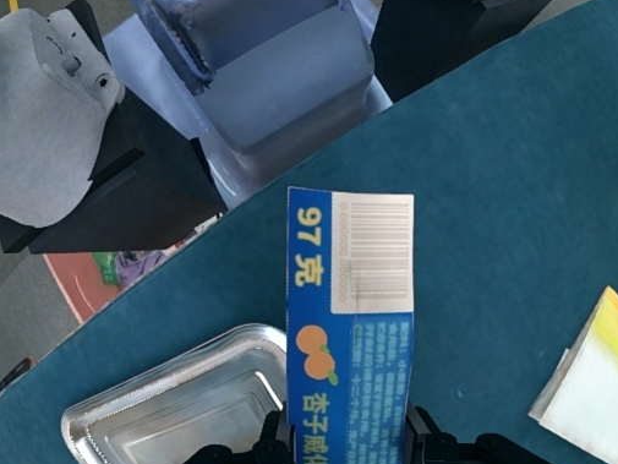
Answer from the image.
How far off is point (70, 290) from whoever took this picture? Answer: 663 mm
How far off is the blue long box at (332, 392) from whoever took this picture? Answer: 123 mm
If I'm looking through this camera, how far away is point (328, 419)? Answer: 123 mm
how far between point (127, 92) and the blue long box at (332, 392) Answer: 373 mm
Point (12, 41) further away than point (153, 27)? Answer: No
Please tell me the depth of point (165, 107) as seen from the camera. Answer: 625 mm
camera to point (127, 92) distance pls Answer: 339 mm
Quick one: depth of point (193, 382)? Answer: 254 mm
